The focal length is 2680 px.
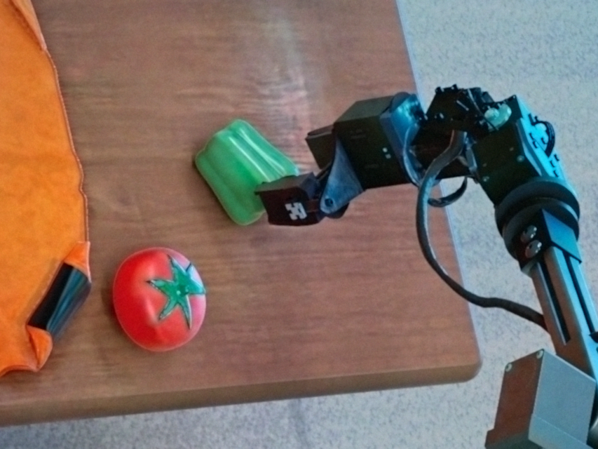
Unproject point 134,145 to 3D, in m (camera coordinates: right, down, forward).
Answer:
(-0.099, -0.047, 1.607)

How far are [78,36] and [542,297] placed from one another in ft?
1.244

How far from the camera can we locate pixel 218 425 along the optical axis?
2557 mm

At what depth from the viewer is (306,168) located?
5.534 feet

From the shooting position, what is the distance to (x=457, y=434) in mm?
2744

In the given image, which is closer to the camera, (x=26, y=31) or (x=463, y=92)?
(x=463, y=92)

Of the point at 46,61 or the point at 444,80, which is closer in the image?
the point at 46,61

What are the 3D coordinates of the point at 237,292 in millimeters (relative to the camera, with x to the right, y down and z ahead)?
(-37, 41, 1619)

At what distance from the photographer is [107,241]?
5.154 ft

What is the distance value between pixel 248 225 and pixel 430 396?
1122mm

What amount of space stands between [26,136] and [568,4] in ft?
5.227

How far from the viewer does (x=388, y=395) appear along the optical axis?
2.703 metres

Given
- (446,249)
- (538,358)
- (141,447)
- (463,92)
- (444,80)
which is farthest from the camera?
(444,80)

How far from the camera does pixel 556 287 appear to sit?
4.483 feet

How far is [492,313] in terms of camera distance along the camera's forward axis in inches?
111.44

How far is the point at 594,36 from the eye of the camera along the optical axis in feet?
10.091

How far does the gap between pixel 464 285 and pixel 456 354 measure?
2.01 inches
